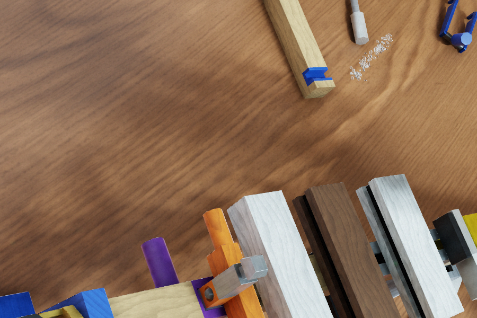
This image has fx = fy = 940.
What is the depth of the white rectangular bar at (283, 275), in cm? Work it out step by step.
True size ≈ 3.5 cm
Edge pixels: (256, 286), (311, 264)
Size in pixels = √((311 − 256)² + (286 − 264)²) = 59 px
Depth = focal length × true size ÷ size in pixels = 940 × 3.5 ÷ 59 = 55.8 cm
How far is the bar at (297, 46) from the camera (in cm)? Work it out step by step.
True size ≈ 3.0 cm
Edge pixels: (284, 52), (314, 39)
Size in pixels = √((314 − 284)² + (52 − 39)²) = 33 px
Depth = focal length × true size ÷ size in pixels = 940 × 3.0 ÷ 33 = 85.5 cm
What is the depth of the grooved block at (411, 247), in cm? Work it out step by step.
True size ≈ 3.6 cm
Edge pixels: (384, 259), (432, 239)
Size in pixels = √((432 − 384)² + (259 − 239)²) = 52 px
Depth = focal length × true size ÷ size in pixels = 940 × 3.6 ÷ 52 = 65.1 cm
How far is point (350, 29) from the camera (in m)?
0.94
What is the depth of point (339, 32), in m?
0.93
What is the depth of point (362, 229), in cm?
59.6
